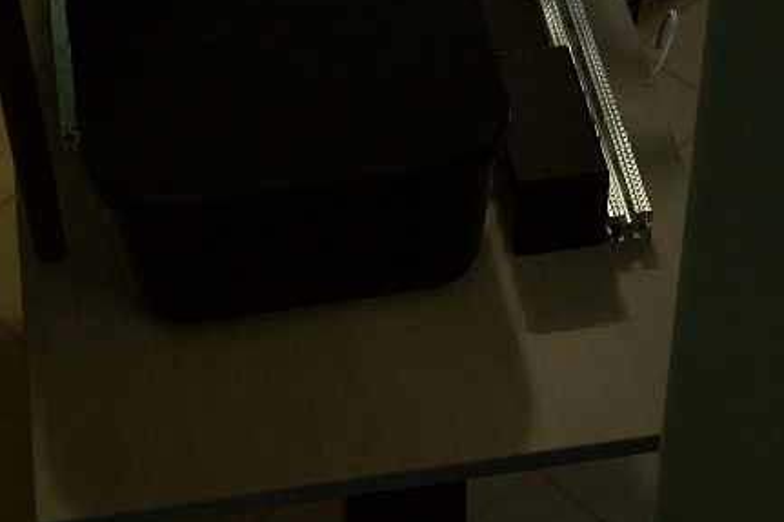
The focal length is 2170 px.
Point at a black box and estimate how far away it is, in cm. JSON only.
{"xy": [270, 10], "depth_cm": 188.8}
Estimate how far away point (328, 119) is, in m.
1.790
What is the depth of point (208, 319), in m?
1.877
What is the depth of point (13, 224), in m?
2.942
